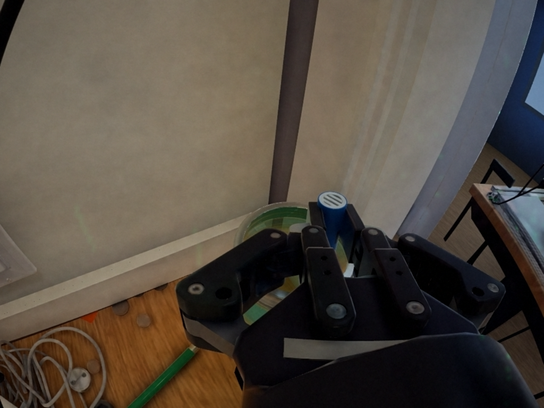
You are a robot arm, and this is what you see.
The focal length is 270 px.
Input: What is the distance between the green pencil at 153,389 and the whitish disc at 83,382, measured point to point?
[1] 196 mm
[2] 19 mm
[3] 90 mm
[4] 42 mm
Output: [3]
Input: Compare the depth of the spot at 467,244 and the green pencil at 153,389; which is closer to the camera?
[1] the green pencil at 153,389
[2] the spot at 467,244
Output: [1]
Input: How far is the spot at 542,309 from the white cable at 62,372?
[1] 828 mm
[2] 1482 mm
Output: [1]
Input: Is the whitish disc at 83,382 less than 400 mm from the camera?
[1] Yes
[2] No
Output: [1]
